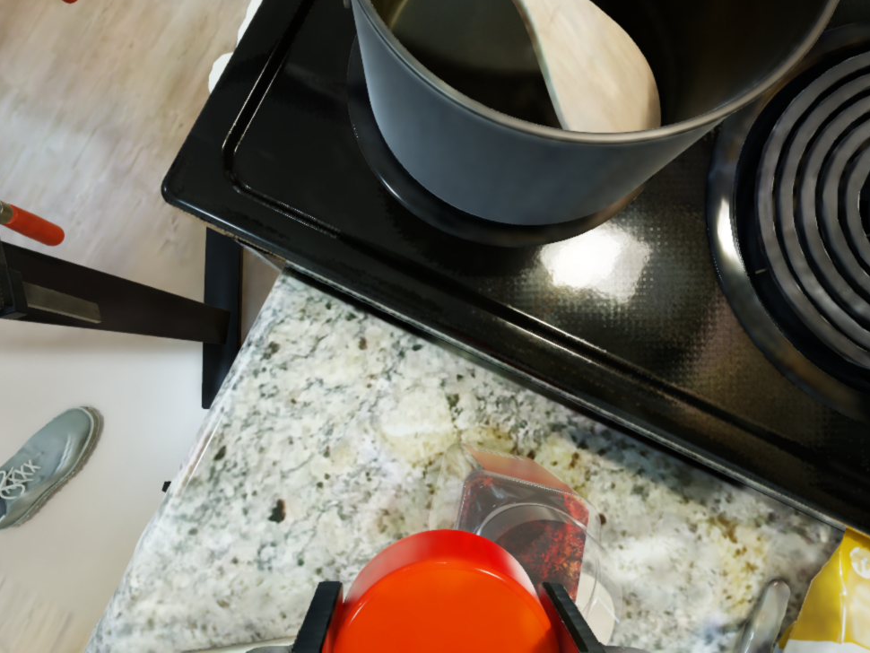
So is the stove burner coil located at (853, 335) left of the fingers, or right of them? right
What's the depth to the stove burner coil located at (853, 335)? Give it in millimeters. roughly 269 mm
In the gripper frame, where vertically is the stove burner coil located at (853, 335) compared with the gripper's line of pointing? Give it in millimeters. up 82 mm
